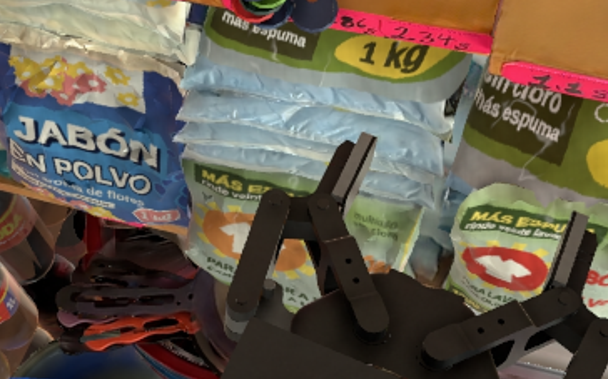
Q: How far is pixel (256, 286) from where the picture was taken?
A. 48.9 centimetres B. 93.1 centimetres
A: A
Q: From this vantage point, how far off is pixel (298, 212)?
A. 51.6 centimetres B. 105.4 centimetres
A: A
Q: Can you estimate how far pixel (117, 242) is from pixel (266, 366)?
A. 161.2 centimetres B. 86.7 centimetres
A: B
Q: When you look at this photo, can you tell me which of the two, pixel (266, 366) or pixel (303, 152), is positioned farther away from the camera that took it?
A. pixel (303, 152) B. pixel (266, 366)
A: A
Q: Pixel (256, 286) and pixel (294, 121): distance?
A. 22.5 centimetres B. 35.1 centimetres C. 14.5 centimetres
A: B
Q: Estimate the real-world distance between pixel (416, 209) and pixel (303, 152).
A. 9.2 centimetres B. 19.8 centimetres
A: A
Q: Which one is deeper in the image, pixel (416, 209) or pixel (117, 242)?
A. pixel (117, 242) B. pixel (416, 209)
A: A
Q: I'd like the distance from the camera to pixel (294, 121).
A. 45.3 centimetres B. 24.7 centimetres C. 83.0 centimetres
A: C
